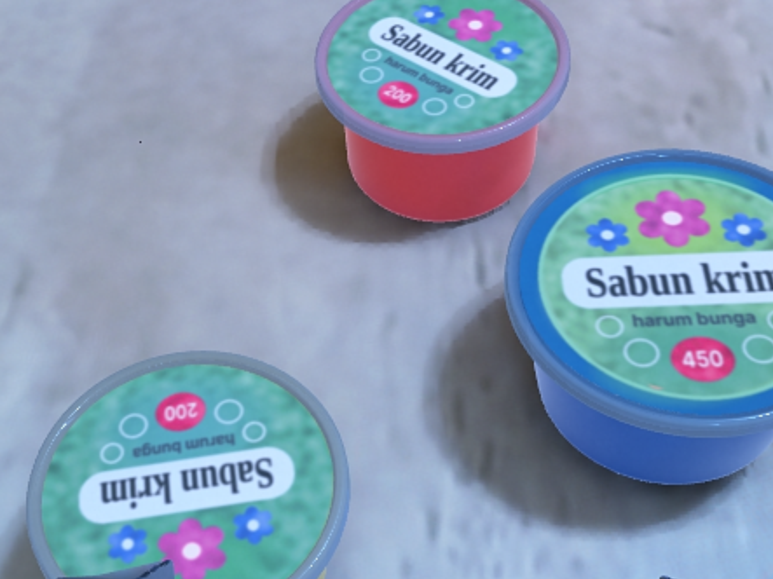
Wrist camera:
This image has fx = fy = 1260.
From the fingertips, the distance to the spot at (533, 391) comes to two hundred thirty-one millimetres.
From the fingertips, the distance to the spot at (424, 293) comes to two hundred sixty millimetres.
